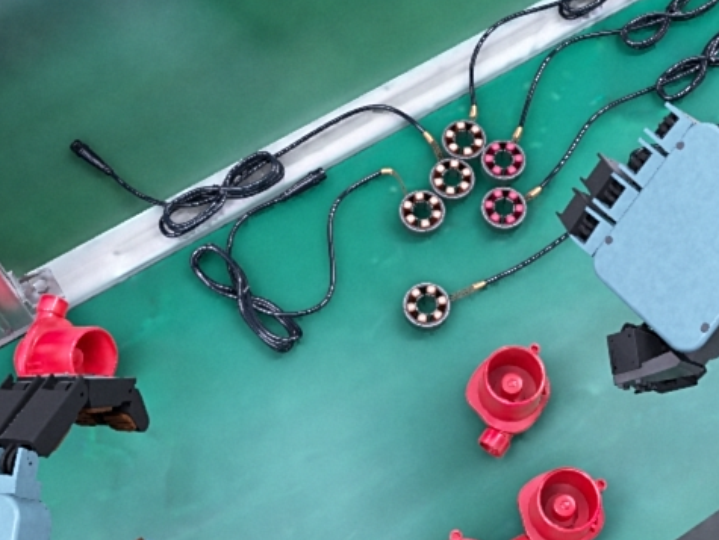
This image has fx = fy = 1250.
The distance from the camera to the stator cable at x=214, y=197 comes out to 0.999 meters.
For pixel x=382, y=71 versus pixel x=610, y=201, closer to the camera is pixel x=610, y=201.
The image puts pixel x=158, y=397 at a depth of 0.952 meters.
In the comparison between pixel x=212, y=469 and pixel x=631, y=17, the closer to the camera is pixel x=212, y=469.
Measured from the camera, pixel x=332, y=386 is 0.952 meters away.
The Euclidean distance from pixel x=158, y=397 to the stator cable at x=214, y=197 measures 0.163 meters.
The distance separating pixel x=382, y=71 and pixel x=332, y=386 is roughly 0.285 meters.
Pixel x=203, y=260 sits 0.993 meters from the camera.
